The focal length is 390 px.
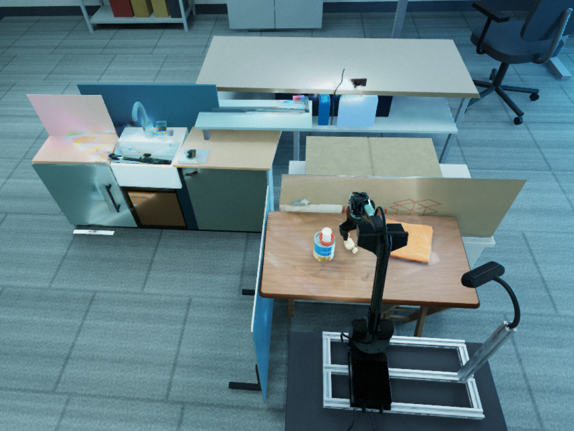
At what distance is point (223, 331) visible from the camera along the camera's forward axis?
1.830 m

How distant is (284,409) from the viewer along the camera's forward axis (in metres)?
1.612

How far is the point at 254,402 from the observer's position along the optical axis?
5.341ft

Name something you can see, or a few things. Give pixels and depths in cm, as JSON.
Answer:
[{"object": "cardboard sheet", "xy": [440, 199], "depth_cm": 130.8}]

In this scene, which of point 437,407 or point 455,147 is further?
point 455,147

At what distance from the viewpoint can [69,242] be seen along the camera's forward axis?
7.139 ft

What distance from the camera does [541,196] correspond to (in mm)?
2383

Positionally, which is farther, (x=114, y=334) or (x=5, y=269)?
(x=5, y=269)

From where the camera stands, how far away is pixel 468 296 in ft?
3.824

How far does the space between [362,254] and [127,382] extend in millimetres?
1184

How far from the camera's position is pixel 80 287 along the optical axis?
1986mm

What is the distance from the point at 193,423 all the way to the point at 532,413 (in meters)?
1.353

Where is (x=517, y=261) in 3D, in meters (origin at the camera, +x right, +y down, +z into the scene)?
(1.181, 0.237, 2.085)

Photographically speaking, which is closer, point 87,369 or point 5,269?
point 87,369

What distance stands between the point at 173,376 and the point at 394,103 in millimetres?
1915

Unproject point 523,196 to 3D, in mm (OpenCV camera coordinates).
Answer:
(1391, -114, 2388)

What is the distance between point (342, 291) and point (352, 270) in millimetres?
82

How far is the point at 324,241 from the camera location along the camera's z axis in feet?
3.921
